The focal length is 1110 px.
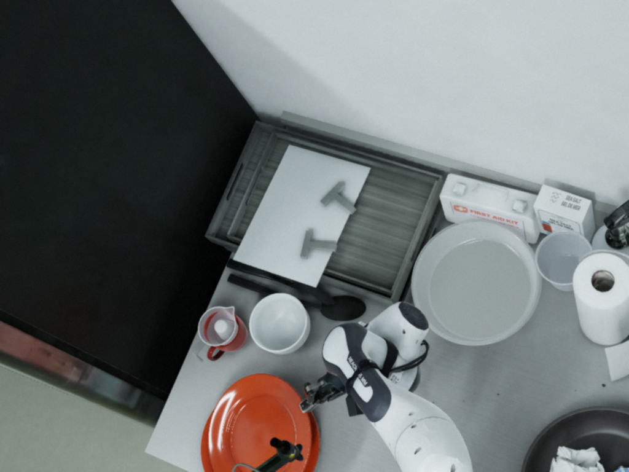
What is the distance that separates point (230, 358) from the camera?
7.949 feet

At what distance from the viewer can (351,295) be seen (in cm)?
239.1

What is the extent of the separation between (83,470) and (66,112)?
183.0 centimetres

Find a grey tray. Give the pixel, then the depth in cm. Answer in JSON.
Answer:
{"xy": [221, 225], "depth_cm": 248.0}

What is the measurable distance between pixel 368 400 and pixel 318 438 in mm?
513

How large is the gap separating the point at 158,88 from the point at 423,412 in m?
0.834

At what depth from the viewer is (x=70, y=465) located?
346.0 cm

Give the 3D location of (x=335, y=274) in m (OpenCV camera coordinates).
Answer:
(0.044, 0.081, 2.339)

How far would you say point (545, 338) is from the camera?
224.6cm

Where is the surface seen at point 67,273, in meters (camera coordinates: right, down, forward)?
(-0.458, 0.070, 2.051)

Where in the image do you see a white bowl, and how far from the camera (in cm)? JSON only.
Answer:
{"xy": [283, 319], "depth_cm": 240.7}

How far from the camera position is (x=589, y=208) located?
84.50 inches

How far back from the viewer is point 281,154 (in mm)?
2490

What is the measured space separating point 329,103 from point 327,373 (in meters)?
0.569

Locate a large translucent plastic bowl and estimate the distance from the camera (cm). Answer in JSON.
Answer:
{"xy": [479, 286], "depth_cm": 230.0}

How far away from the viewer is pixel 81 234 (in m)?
2.052

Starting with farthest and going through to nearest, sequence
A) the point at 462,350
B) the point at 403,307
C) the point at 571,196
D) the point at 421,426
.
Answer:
the point at 462,350 > the point at 571,196 > the point at 403,307 > the point at 421,426

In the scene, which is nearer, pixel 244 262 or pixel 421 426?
pixel 421 426

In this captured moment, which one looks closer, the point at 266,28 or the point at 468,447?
the point at 266,28

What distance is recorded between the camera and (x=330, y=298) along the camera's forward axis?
7.793 ft

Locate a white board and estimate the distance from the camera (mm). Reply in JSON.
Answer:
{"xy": [276, 211], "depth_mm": 2422}
